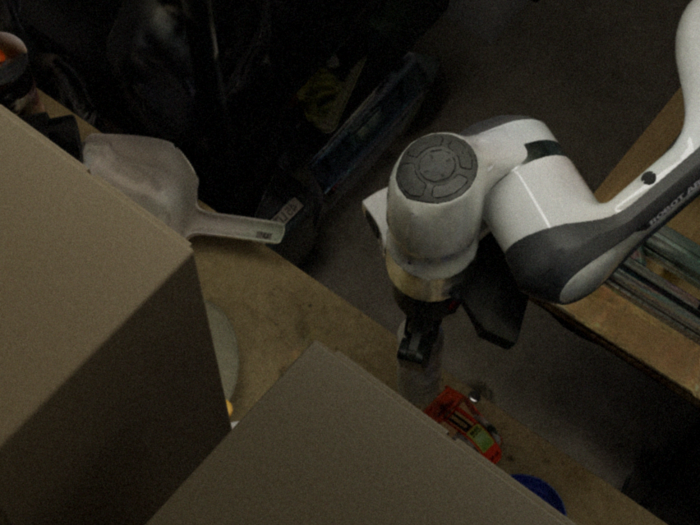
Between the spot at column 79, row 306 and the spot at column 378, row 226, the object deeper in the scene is the spot at column 378, row 226.
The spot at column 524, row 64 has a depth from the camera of 3.08 meters.
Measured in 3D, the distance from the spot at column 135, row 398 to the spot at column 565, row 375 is 2.04 meters.
